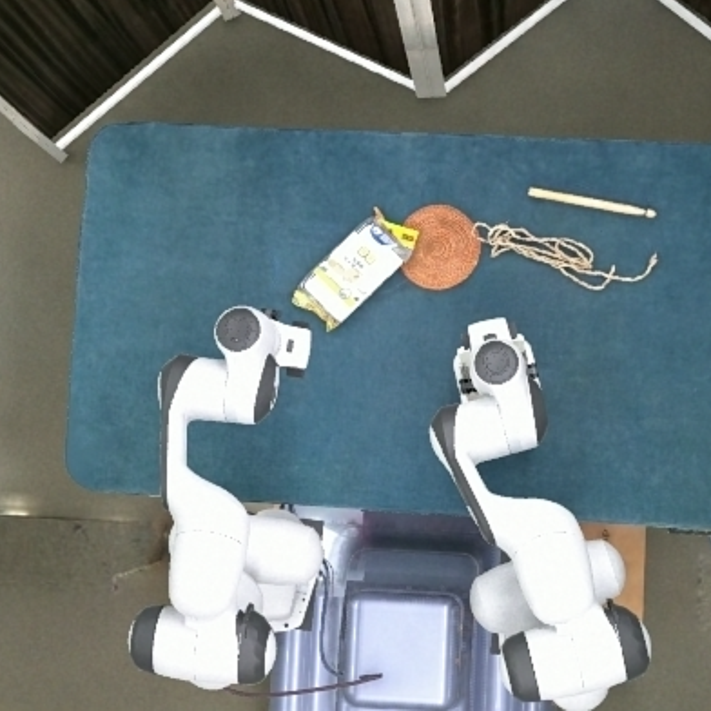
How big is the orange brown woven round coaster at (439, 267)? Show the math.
Real size ~ 15.9 cm
Opposite edges: (440, 205), (440, 289)
Size in the image = 289 - 205 = 84 px
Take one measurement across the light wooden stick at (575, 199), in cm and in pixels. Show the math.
Real size ~ 23.5 cm
Opposite edges: (529, 191), (656, 214)
Size in the image = sqrt((656 - 529)**2 + (214 - 191)**2) = 129 px
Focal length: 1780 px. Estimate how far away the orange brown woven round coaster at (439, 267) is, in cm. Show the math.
Depth = focal length * real size / size in the image = 1780 * 15.9 / 84 = 336.9 cm
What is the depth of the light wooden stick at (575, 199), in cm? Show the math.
Depth = focal length * real size / size in the image = 1780 * 23.5 / 129 = 324.3 cm
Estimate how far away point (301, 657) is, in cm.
359.7
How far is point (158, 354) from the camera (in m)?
3.35
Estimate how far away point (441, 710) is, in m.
3.21
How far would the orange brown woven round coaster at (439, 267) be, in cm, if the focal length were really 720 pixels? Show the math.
Depth = focal length * real size / size in the image = 720 * 15.9 / 84 = 136.3 cm
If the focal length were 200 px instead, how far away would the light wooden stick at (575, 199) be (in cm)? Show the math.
Depth = focal length * real size / size in the image = 200 * 23.5 / 129 = 36.4 cm
